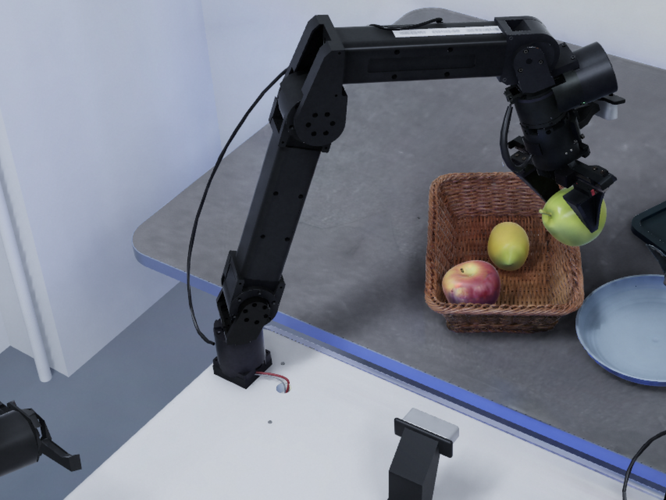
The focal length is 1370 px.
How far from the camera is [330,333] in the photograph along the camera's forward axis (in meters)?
1.78

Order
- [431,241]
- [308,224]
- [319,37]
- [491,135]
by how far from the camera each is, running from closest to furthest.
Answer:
[319,37]
[431,241]
[308,224]
[491,135]

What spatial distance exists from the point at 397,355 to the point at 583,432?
0.26 m

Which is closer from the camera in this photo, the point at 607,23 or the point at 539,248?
the point at 539,248

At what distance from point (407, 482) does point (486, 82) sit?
0.92m

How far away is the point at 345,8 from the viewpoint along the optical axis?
100.77 inches

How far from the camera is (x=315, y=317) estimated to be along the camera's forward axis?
1806mm

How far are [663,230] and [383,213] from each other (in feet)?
1.28

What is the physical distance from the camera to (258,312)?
1630mm

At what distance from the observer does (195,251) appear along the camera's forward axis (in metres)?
1.93

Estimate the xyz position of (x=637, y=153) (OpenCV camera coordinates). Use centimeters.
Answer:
(45.1, -14.3, 203.3)

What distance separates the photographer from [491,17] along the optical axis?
2.36 m

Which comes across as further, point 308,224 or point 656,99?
point 656,99

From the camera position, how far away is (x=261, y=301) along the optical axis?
5.329 feet

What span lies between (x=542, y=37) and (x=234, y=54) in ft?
4.58

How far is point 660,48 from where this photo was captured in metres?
2.19

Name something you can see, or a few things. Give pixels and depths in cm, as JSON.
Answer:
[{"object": "red peach", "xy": [482, 288], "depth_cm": 171.0}, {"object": "yellow lemon", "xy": [512, 251], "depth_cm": 178.8}]

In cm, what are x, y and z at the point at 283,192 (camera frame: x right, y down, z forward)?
(-5.7, -6.5, 155.2)
